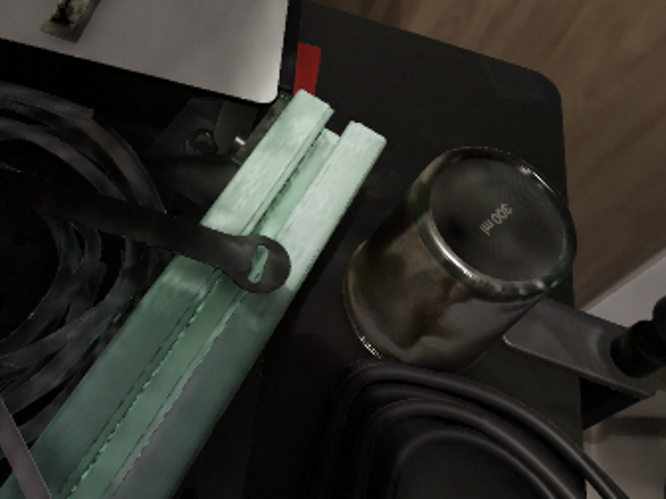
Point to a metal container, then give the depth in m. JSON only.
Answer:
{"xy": [488, 218], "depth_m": 0.272}

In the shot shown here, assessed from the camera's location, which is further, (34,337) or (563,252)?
(563,252)

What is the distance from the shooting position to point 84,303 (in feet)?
0.84

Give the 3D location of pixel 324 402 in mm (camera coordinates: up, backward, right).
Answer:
(-56, -294, -4)

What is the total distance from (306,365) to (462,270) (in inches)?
3.01

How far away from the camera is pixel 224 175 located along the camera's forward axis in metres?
0.28

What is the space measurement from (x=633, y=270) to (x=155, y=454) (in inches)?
40.74

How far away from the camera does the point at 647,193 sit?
1.00 meters

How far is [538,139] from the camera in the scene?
15.68 inches

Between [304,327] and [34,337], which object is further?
[304,327]

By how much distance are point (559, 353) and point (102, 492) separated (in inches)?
7.61

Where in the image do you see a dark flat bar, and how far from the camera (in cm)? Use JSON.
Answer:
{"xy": [44, 191], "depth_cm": 24.7}

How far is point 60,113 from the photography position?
11.11 inches

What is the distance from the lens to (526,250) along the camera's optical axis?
0.887 ft

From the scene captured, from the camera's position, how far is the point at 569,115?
2.988 ft

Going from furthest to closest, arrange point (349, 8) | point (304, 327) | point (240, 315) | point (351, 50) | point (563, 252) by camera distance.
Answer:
point (349, 8), point (351, 50), point (304, 327), point (563, 252), point (240, 315)

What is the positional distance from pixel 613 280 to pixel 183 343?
1024 millimetres

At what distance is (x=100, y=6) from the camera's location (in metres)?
0.28

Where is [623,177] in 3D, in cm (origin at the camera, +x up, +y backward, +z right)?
(8.7, -98.3, 34.7)
